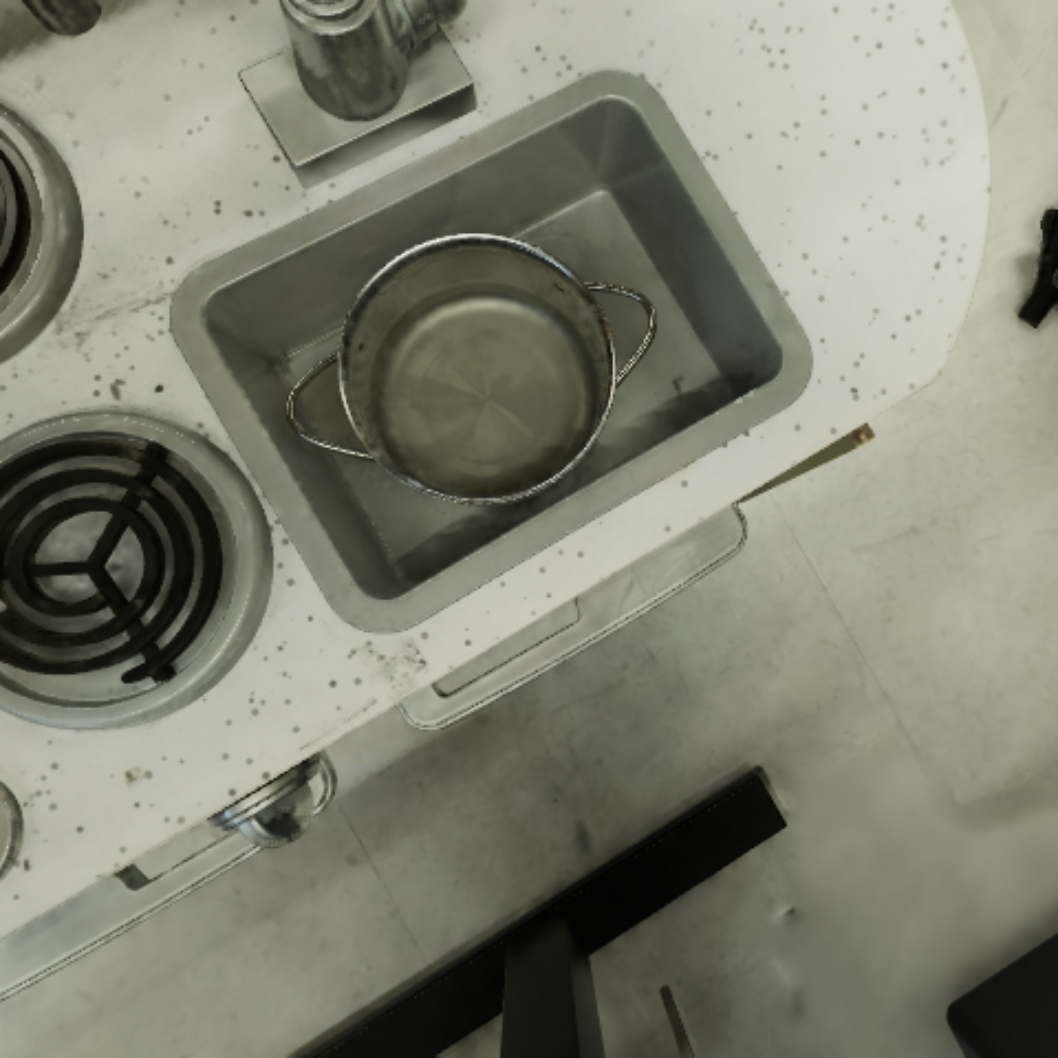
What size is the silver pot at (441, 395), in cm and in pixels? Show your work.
True size ≈ 13.1 cm
Opposite edges: (348, 311), (603, 425)
Size in the image = sqrt((603 - 348)^2 + (425 - 311)^2) = 279 px
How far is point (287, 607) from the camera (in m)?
0.34
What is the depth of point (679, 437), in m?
0.36
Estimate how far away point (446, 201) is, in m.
0.38
